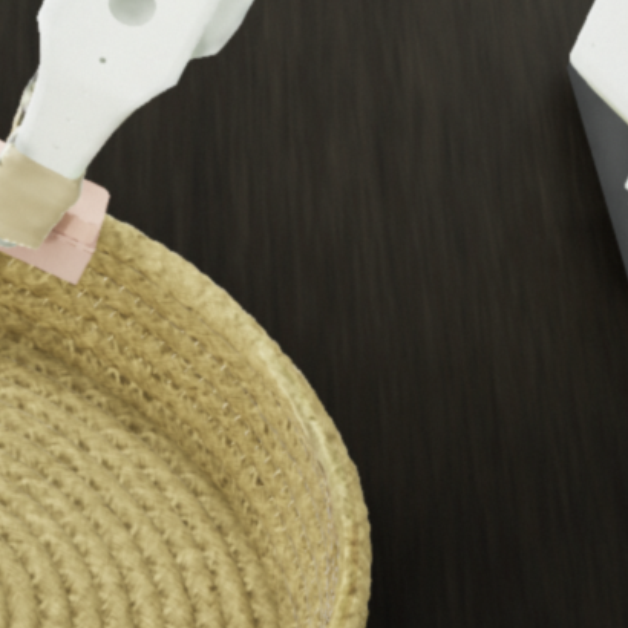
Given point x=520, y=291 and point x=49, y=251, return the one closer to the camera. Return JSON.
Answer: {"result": "point x=49, y=251"}
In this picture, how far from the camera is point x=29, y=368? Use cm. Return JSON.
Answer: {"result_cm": 77.7}
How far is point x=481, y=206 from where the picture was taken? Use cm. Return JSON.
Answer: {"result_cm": 88.5}
